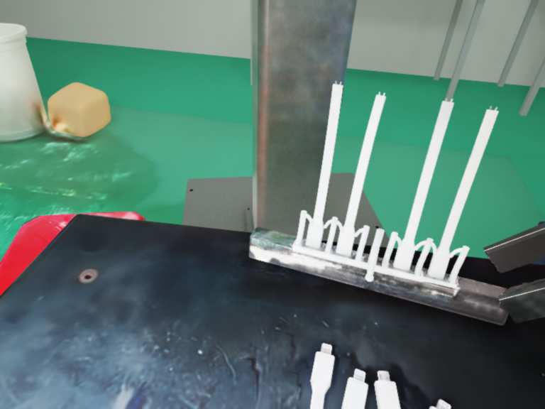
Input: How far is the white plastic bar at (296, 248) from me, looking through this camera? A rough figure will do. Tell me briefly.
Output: Its depth is about 26 cm.
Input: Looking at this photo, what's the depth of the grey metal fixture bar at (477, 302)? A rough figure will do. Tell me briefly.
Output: I'd say 24 cm.
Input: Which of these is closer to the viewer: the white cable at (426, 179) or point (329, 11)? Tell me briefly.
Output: The white cable at (426, 179) is closest.
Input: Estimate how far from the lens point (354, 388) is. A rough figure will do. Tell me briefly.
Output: Roughly 20 cm.
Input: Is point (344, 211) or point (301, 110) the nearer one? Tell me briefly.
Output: Point (301, 110).
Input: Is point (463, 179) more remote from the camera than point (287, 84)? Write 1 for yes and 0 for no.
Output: 0
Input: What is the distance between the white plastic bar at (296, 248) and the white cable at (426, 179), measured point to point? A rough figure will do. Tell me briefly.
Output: The distance is about 10 cm.
